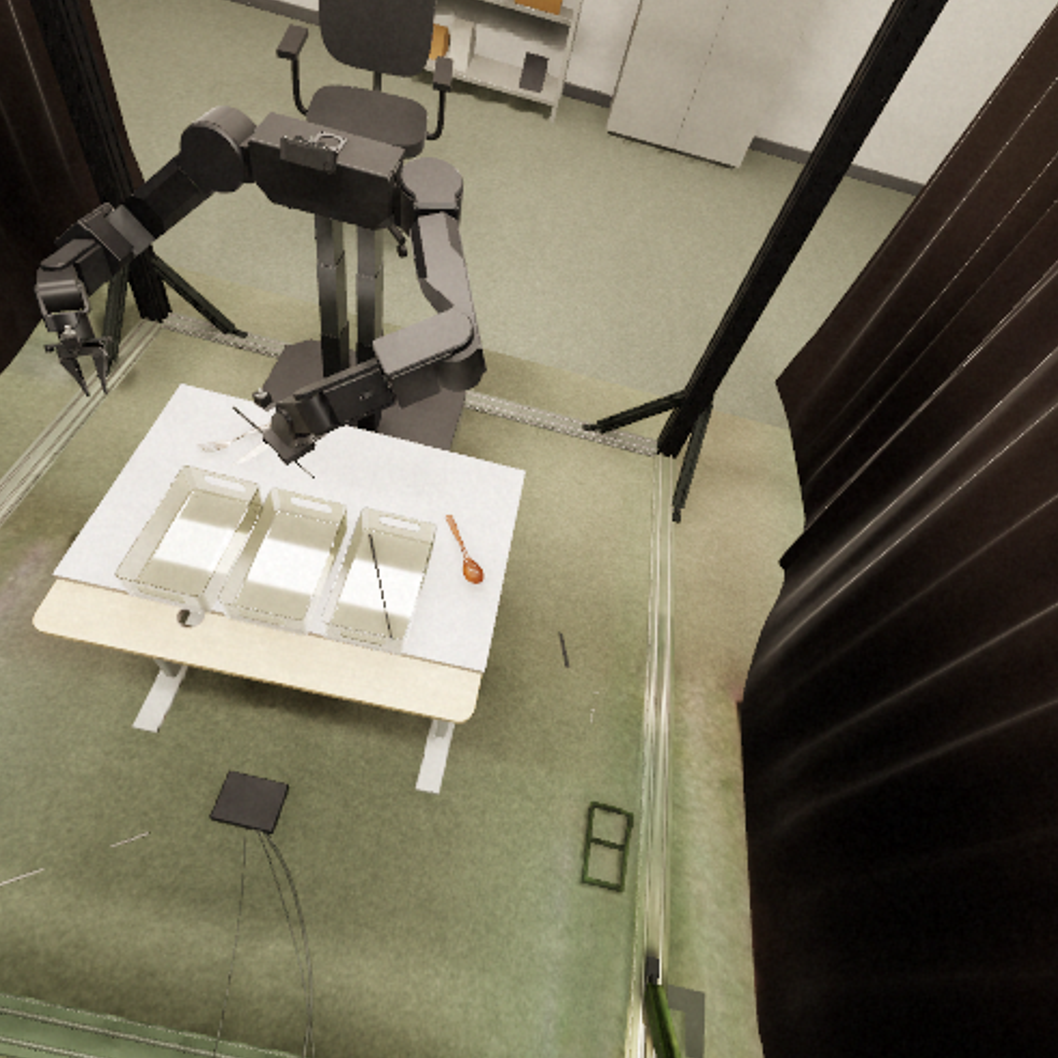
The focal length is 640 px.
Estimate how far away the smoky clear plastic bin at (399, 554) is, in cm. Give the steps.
True size: about 27.0 cm
Edges: (359, 646), (396, 514)
Size in pixels = sqrt((396 - 359)^2 + (646 - 514)^2) = 137 px
Distance from the camera = focal length * true size / size in pixels = 640 * 27.0 / 137 = 126.1 cm
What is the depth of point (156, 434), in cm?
136.4
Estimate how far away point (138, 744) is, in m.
1.59
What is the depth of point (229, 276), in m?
2.59
